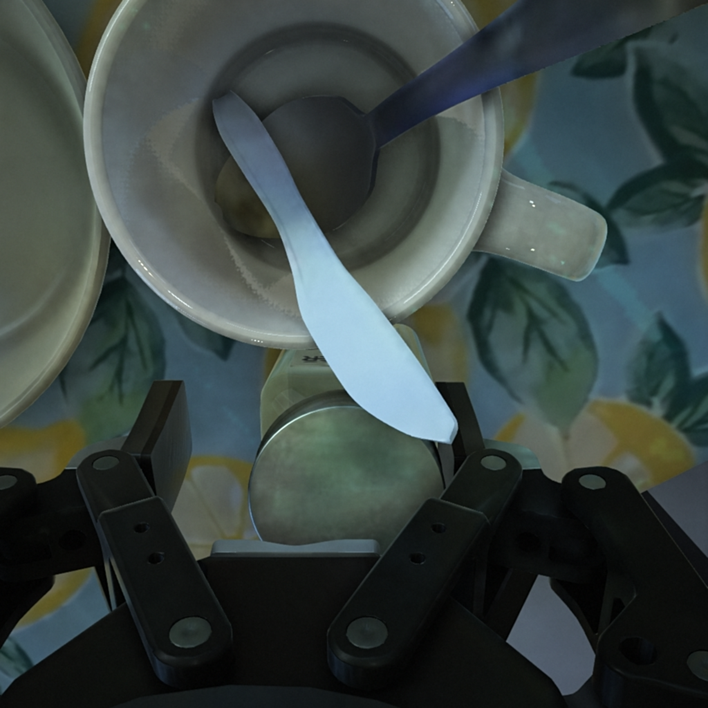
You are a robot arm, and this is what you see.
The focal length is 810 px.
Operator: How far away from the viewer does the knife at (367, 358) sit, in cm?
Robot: 15.5 centimetres.
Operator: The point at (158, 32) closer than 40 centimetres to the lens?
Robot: Yep
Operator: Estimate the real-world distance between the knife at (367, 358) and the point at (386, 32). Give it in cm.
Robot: The distance is about 10.9 centimetres.
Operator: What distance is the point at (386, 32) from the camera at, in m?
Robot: I'd estimate 0.219 metres.
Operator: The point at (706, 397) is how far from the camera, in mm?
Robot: I'd estimate 272 millimetres.
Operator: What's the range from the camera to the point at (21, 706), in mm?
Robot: About 113 millimetres from the camera.
